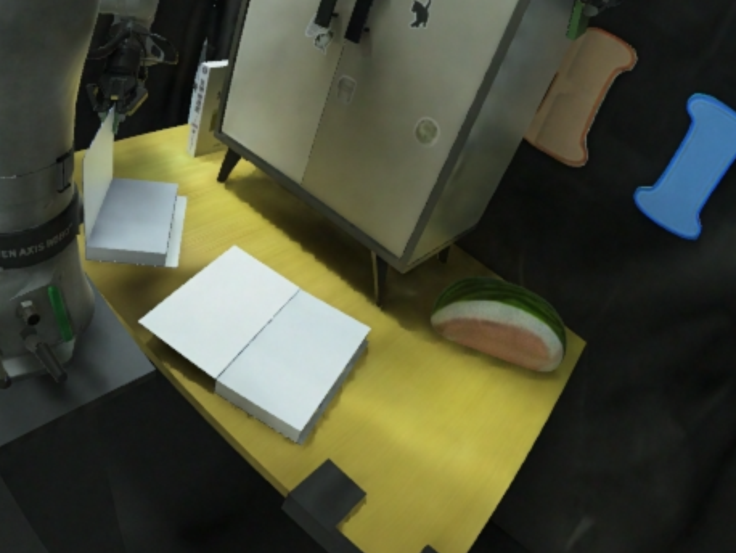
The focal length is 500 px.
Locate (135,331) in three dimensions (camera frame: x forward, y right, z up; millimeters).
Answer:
(748, -373, -86)

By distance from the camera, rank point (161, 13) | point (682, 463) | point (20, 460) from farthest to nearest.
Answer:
point (161, 13)
point (682, 463)
point (20, 460)

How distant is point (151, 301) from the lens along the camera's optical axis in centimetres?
80.8

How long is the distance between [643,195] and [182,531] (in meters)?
1.393

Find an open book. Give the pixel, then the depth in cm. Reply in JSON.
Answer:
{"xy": [280, 378], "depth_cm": 73.8}

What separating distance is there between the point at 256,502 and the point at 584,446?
36.81 inches

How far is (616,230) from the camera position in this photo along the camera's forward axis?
3.371 feet

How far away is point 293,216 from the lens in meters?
1.139

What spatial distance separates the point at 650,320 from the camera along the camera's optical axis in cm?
102.0

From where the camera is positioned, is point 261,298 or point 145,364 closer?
point 145,364

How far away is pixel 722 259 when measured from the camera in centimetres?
86.2

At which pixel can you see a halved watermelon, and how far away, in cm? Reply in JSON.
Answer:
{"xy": [466, 303], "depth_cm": 93.2}

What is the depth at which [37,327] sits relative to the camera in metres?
0.391

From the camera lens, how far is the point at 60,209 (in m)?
0.366

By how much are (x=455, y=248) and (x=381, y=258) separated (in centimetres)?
40.4

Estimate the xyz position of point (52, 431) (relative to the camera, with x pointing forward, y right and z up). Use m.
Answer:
(0.452, -0.342, -0.164)

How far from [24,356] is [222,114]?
0.774m

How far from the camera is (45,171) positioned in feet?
1.066

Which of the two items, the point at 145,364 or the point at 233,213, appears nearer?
the point at 145,364
